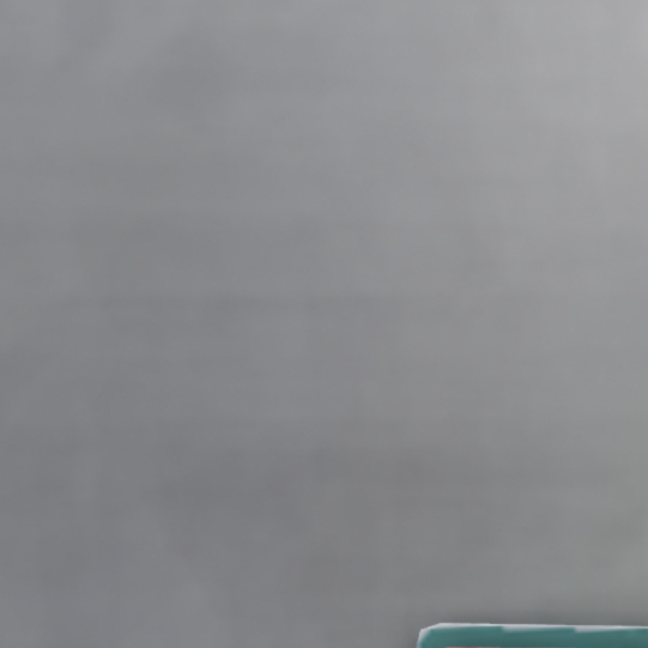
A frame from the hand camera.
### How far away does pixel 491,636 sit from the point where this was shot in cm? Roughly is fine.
It's roughly 16 cm from the lens.

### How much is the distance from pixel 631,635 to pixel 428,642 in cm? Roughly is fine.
Approximately 2 cm.

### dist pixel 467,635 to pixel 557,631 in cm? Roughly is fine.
The distance is about 1 cm.

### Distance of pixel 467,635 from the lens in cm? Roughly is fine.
Estimated at 16 cm.

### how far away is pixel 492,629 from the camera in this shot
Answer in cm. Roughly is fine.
16 cm.

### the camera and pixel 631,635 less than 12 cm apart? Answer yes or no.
No

